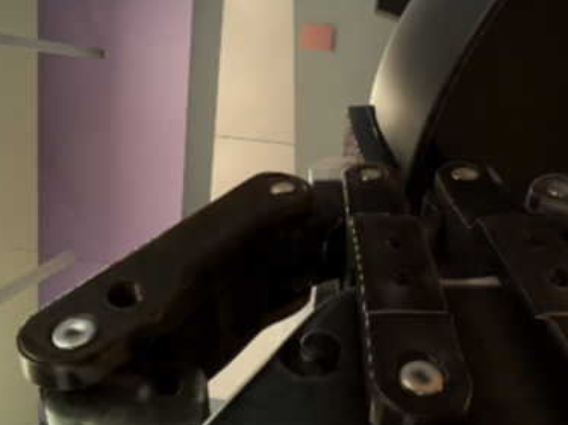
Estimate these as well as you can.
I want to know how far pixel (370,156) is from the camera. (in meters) 0.131
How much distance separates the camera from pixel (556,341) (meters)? 0.075
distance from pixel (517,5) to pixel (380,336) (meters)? 0.151
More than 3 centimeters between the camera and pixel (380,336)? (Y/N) Y
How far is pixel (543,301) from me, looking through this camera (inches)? 3.2
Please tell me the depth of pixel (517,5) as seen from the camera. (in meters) 0.184
